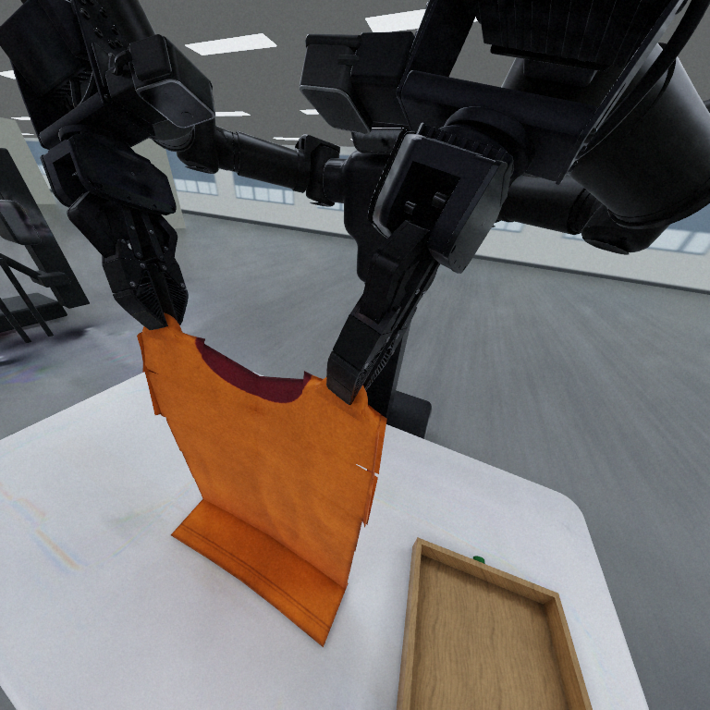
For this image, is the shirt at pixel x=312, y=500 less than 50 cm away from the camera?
yes
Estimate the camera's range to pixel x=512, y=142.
11.5 cm
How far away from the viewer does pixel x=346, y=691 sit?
30.1 cm
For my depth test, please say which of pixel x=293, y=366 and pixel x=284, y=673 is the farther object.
pixel x=293, y=366
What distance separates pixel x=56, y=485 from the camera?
46.6 cm
